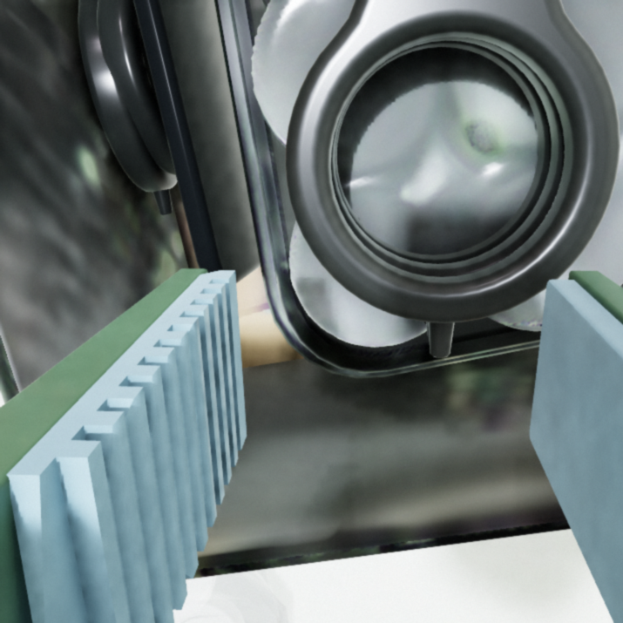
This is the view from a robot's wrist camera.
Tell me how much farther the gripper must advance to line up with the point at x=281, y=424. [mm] 89mm
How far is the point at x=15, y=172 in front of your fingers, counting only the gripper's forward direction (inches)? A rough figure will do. 2in
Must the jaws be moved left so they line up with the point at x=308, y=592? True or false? true
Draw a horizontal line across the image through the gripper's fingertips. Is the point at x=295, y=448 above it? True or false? false
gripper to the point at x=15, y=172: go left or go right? left
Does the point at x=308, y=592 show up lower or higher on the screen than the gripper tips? lower
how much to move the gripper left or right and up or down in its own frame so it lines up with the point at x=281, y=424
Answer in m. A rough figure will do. left by 0.03m, then down by 0.06m
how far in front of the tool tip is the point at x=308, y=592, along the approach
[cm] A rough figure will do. 14cm
